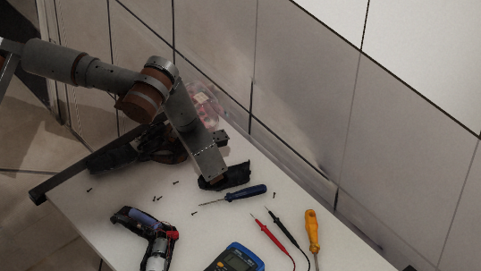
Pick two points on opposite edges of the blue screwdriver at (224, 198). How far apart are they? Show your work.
True size ≈ 13.3 cm
Endpoints: (198, 206), (266, 187)
Size in pixels = √((266 − 198)² + (206 − 187)²) = 71 px
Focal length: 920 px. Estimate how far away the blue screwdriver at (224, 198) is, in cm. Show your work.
Depth = focal length × true size ÷ size in pixels = 920 × 13.3 ÷ 71 = 172.3 cm
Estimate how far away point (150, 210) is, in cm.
172.3
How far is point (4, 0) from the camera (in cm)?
309.5
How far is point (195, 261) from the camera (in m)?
1.650
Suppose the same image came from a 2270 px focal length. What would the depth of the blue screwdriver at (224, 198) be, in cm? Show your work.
Depth = focal length × true size ÷ size in pixels = 2270 × 13.3 ÷ 71 = 425.2 cm
